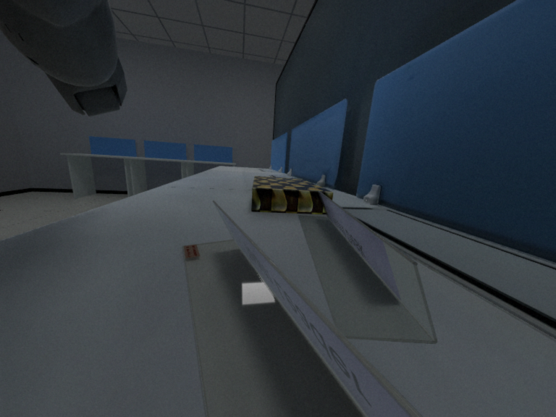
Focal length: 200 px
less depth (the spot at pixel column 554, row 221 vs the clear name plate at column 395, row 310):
clear name plate at column 395, row 310
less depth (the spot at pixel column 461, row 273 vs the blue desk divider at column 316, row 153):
spot at pixel column 461, row 273
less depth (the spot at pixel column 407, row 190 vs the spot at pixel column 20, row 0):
spot at pixel column 20, row 0
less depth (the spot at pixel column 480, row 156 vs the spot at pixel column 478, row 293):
spot at pixel column 478, row 293
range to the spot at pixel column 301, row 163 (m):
1.15
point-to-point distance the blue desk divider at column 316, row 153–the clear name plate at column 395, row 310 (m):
0.87
